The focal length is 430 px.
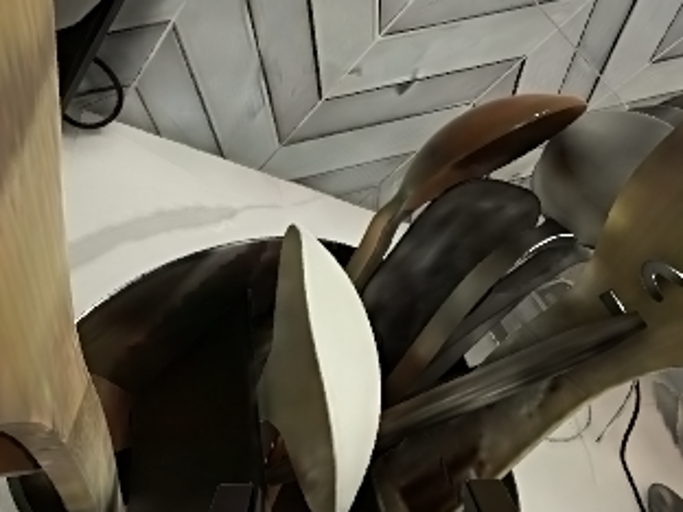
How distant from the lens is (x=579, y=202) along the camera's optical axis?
0.169 metres

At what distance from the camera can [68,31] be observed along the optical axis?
206 millimetres

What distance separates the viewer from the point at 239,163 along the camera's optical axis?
431 millimetres

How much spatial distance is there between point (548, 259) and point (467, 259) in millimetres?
47

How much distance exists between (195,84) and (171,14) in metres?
0.064

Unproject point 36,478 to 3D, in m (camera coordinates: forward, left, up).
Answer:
(0.215, 0.135, -0.091)

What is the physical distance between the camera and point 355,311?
128 mm

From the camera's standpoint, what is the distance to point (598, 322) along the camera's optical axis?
142mm

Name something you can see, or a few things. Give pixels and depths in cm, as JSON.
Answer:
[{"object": "white utensil", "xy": [303, 381], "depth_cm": 17.2}, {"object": "reddish-brown spoon", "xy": [502, 121], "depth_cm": 13.1}]

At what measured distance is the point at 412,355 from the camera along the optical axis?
20.9 cm

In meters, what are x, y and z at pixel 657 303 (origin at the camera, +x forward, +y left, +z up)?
(0.135, -0.091, -0.010)

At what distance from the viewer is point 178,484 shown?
0.206m

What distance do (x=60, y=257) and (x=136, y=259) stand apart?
25.2cm

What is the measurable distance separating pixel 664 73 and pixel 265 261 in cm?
54.9

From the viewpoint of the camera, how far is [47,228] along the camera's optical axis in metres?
0.062
